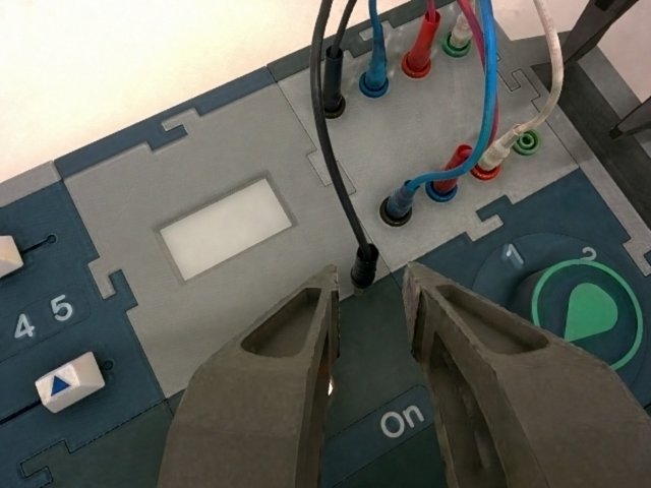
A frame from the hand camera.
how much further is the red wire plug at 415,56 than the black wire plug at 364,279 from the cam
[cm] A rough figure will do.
4
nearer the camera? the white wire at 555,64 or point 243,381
point 243,381
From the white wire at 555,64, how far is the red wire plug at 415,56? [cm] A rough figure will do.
8
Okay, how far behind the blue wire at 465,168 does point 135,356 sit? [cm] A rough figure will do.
4
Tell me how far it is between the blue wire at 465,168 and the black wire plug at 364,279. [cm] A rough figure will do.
5
